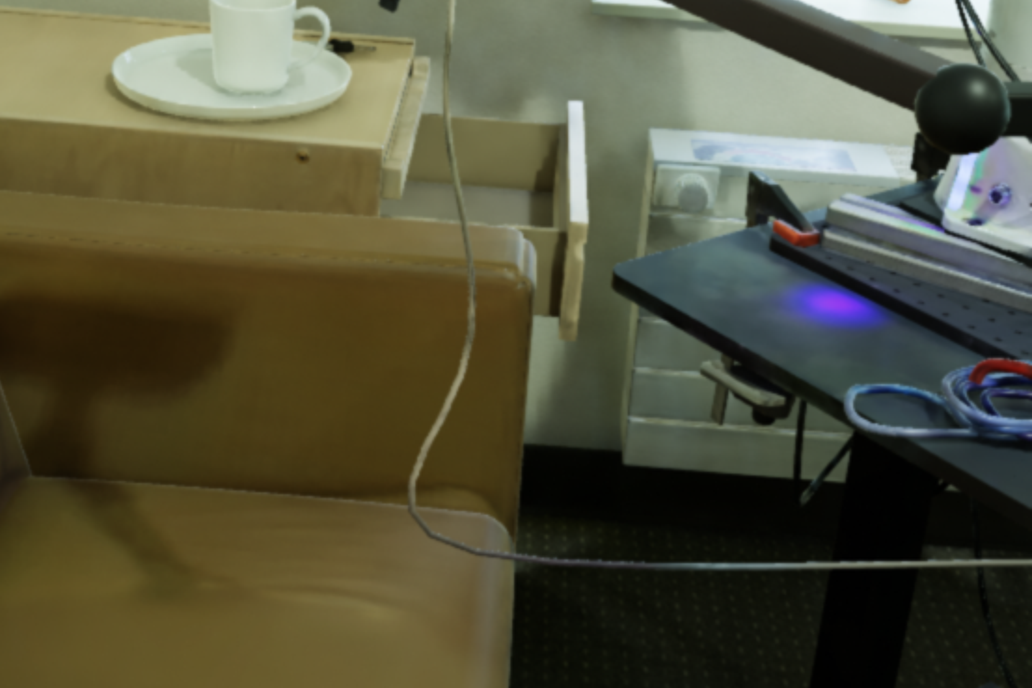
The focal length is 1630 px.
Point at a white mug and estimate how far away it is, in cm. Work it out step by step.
Location: (239, 62)
Endpoints: (212, 41), (327, 41)
Span in pixels = 327 - 212 = 115 px
True span: about 12.3 cm
Depth = focal length * true span / span in pixels = 1630 * 12.3 / 115 = 174.3 cm
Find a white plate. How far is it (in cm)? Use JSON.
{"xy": [190, 71], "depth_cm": 182.6}
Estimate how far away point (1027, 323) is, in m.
1.31
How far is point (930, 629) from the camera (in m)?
2.14
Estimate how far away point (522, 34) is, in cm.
210.5
